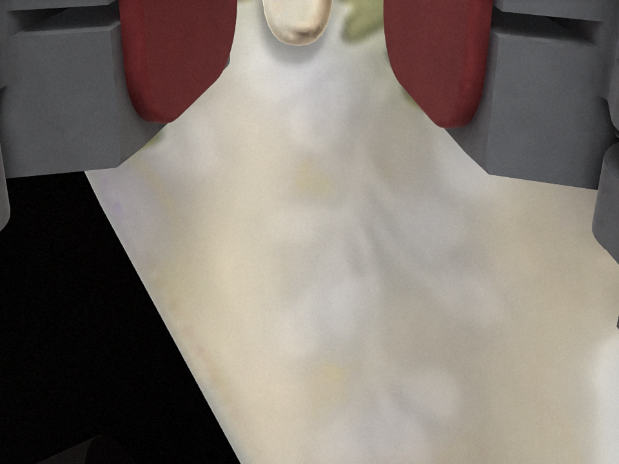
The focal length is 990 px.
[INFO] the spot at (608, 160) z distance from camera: 9.8cm.
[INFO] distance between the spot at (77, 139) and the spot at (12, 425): 76.2cm.
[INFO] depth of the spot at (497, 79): 10.4cm.
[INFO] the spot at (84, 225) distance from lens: 81.5cm.
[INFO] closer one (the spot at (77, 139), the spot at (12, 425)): The spot at (77, 139).
